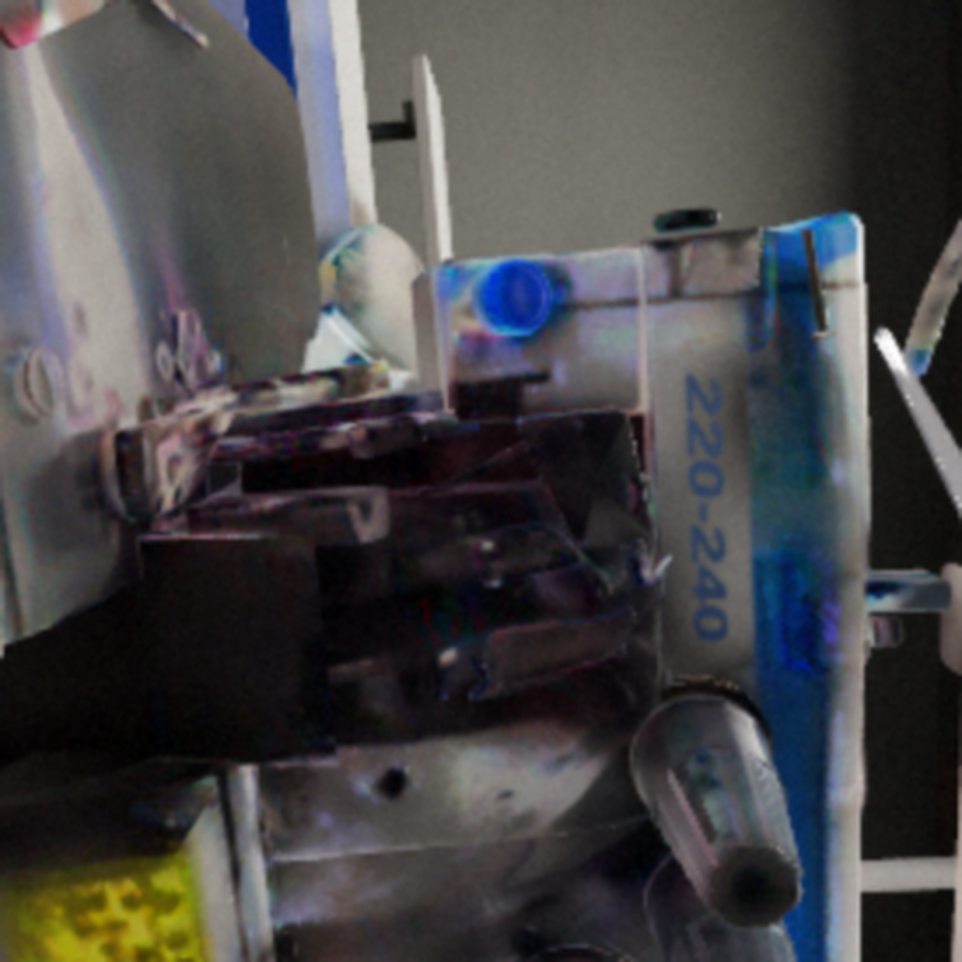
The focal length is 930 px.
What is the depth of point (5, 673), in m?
0.158
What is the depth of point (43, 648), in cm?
15.8
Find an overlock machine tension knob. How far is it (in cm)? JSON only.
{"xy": [753, 876], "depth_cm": 13.6}
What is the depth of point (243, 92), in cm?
23.6
